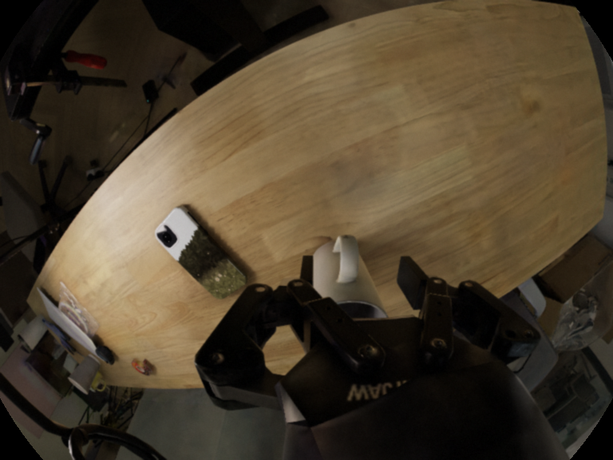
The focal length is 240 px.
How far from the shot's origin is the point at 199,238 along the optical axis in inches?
11.98

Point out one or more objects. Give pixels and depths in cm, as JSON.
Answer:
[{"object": "grey paper cup", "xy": [88, 370], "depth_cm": 47.7}]

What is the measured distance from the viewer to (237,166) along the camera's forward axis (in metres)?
0.275

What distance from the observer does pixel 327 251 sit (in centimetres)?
28.8

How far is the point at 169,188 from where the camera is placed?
286 millimetres

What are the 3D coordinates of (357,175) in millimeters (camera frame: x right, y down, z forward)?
(60, -65, 276)

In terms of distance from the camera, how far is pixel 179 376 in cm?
49.6

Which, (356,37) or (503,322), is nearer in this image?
(503,322)

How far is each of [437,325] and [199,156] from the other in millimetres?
293

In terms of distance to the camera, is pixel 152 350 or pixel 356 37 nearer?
pixel 356 37

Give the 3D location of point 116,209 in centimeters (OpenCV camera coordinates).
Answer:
(-30.4, -3.3, 30.0)

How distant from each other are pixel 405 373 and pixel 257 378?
49mm

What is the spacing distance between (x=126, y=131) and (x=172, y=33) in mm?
647

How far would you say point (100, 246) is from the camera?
13.05 inches

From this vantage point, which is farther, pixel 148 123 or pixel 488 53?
pixel 148 123

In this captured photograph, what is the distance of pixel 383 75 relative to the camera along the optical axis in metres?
0.225

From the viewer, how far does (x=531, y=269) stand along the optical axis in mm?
333

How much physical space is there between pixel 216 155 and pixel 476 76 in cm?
35.1
